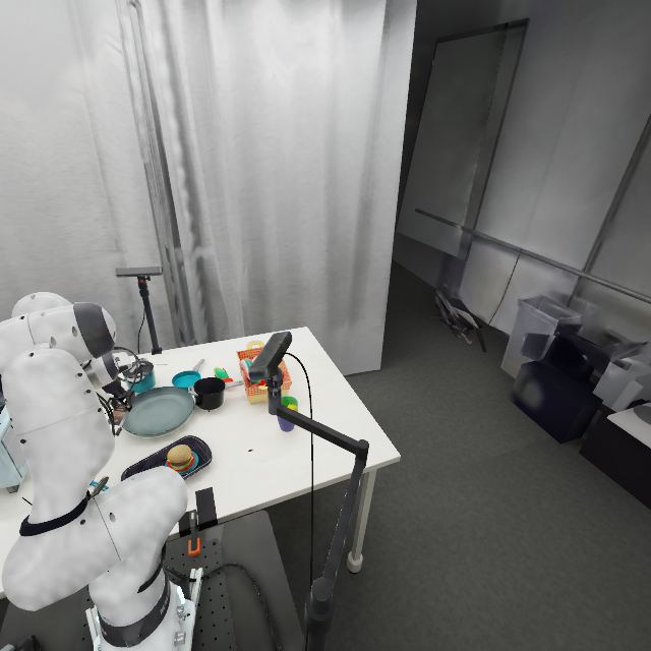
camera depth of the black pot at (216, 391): 1.43 metres
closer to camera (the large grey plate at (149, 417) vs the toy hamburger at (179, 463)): The toy hamburger
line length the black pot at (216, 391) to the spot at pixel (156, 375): 0.30 metres
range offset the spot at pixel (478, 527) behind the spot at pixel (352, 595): 0.29 metres
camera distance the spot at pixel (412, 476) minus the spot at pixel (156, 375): 0.56 metres
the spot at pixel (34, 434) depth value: 0.51 metres
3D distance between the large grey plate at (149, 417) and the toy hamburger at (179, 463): 0.30 metres
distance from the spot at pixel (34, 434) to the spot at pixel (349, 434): 0.97 metres
